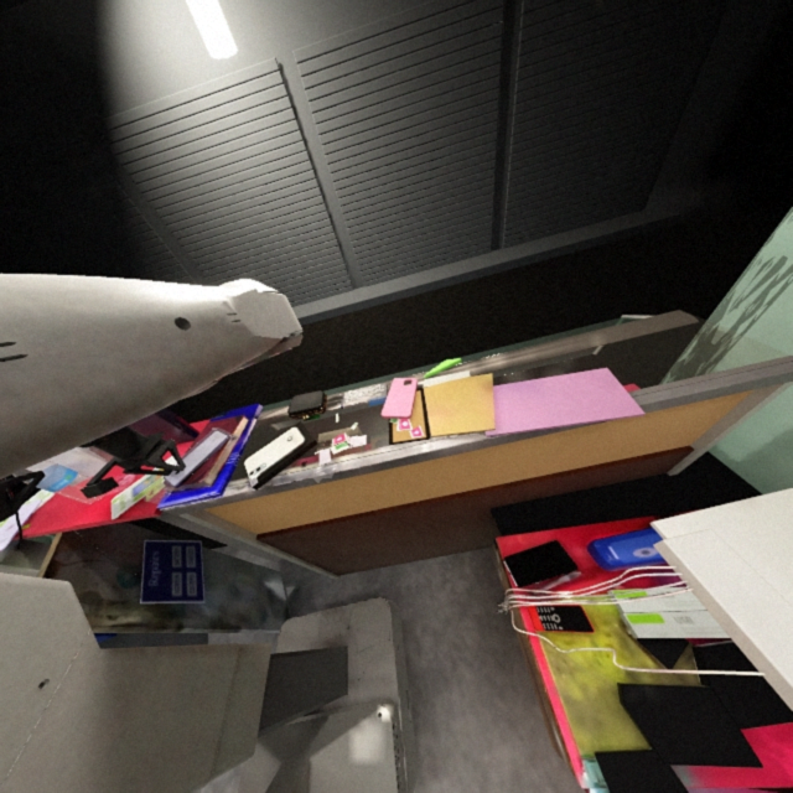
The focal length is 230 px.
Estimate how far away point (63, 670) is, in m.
0.264
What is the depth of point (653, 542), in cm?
61.1
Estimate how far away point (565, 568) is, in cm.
65.4
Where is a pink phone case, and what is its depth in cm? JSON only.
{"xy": [392, 408], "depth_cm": 62.3}
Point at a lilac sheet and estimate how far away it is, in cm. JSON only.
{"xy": [570, 393], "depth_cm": 54.2}
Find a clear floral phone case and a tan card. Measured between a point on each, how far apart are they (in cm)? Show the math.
Clear floral phone case: pixel (362, 393), depth ~ 70.2 cm
Tan card: pixel (465, 395), depth ~ 60.3 cm
Difference across the image ~ 28.0 cm
Depth difference = 70.2 - 60.3 = 9.9 cm
Straight-line distance = sqrt(difference across the image**2 + depth difference**2) = sqrt(28.0**2 + 9.9**2) = 29.7 cm
